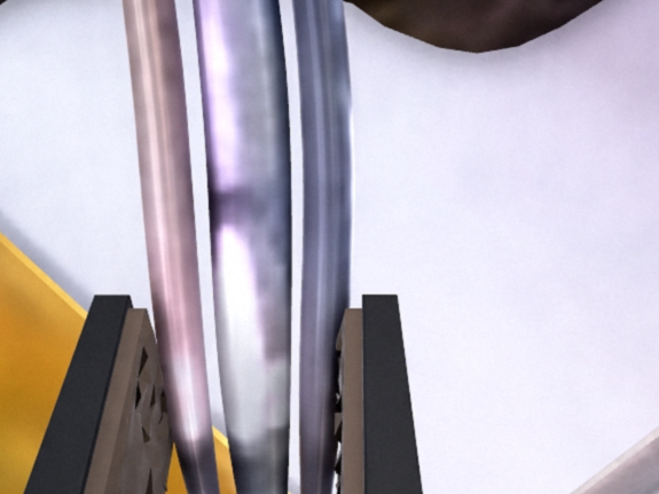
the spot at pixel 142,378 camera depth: 9.8 centimetres
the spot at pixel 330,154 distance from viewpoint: 9.7 centimetres
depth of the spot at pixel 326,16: 9.3 centimetres
